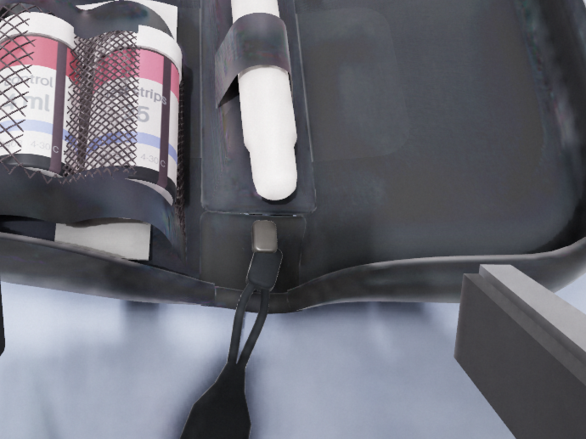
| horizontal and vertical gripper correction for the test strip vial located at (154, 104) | 2 centimetres to the left, then 2 centimetres up |
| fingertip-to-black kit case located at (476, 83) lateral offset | 8 centimetres to the right |
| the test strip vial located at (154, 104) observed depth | 16 centimetres |
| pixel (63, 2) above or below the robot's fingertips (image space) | above |
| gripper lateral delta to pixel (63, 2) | 5 centimetres to the left |
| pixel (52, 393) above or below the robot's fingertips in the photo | below |
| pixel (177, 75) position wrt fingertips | 1 centimetre to the left, then 3 centimetres up, then 10 centimetres forward |
